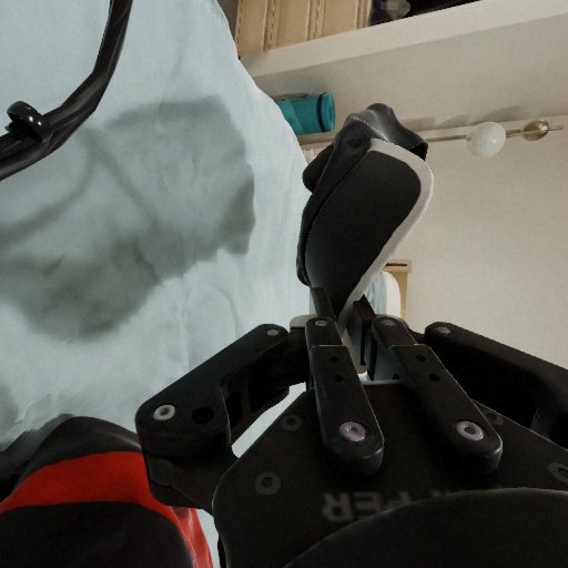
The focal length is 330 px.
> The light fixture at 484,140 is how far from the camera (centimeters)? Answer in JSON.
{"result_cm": 152.2}
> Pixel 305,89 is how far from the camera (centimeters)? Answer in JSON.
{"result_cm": 177.3}
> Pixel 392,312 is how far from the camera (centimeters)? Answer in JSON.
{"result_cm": 140.0}
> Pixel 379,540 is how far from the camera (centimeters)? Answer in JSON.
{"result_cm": 3.7}
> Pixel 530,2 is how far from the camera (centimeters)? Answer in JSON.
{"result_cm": 128.4}
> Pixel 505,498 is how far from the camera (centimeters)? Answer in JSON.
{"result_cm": 3.8}
